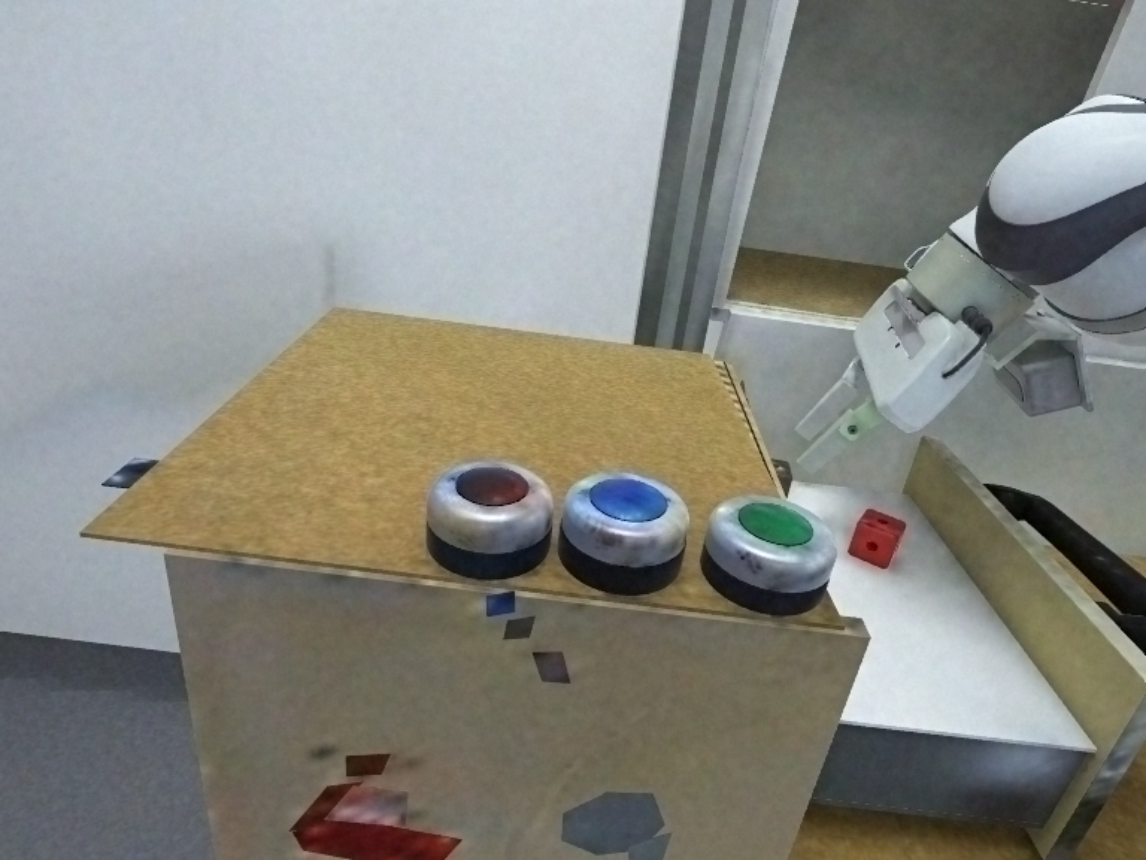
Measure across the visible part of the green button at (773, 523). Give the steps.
True size: about 4.0 cm
Edges: (738, 515), (811, 533)
Size in the image = sqrt((811 - 738)^2 + (533 - 515)^2) = 75 px
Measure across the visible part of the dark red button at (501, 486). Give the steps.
True size: about 3.9 cm
Edges: (456, 486), (527, 486)
Size in the image = 527 - 456 = 71 px
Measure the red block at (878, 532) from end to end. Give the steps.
True size: about 4.6 cm
Edges: (866, 562), (886, 514)
Size in the image = sqrt((886 - 866)^2 + (562 - 514)^2) = 52 px
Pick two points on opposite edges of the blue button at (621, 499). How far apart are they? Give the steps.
True size: about 4.2 cm
Edges: (591, 493), (665, 508)
Size in the image = sqrt((665 - 591)^2 + (508 - 493)^2) = 76 px
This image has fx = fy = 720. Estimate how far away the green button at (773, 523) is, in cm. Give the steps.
Distance from the camera = focal length * true size / size in the image = 720 * 4.0 / 75 = 38.4 cm
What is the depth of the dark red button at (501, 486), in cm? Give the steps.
Distance from the camera = focal length * true size / size in the image = 720 * 3.9 / 71 = 39.5 cm
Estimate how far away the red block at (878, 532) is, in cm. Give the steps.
Distance from the camera = focal length * true size / size in the image = 720 * 4.6 / 52 = 63.7 cm
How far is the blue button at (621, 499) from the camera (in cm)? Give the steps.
Distance from the camera = focal length * true size / size in the image = 720 * 4.2 / 76 = 39.8 cm
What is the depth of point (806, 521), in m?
0.401
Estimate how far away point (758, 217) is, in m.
1.064
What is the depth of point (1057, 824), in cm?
48.6
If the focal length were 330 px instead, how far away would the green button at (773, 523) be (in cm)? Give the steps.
Distance from the camera = focal length * true size / size in the image = 330 * 4.0 / 75 = 17.6 cm
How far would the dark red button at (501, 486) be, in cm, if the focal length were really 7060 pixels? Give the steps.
Distance from the camera = focal length * true size / size in the image = 7060 * 3.9 / 71 = 387.8 cm
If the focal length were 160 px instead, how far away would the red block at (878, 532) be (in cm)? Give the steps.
Distance from the camera = focal length * true size / size in the image = 160 * 4.6 / 52 = 14.2 cm
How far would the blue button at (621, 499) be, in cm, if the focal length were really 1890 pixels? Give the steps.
Distance from the camera = focal length * true size / size in the image = 1890 * 4.2 / 76 = 104.4 cm
